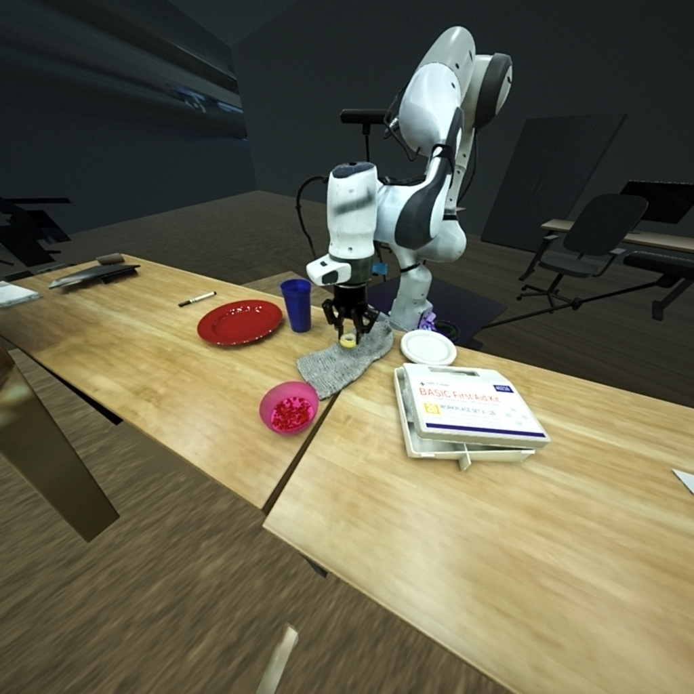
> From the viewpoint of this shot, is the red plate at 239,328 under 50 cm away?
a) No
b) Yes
a
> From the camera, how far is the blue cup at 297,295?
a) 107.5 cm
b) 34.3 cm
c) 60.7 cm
c
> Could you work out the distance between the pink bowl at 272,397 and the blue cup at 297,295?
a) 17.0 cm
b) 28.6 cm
b
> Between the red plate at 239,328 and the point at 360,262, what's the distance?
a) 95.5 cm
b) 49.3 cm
b
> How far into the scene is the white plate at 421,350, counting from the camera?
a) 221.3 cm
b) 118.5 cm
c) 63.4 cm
c
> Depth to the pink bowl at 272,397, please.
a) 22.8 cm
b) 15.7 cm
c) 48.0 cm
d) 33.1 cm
c
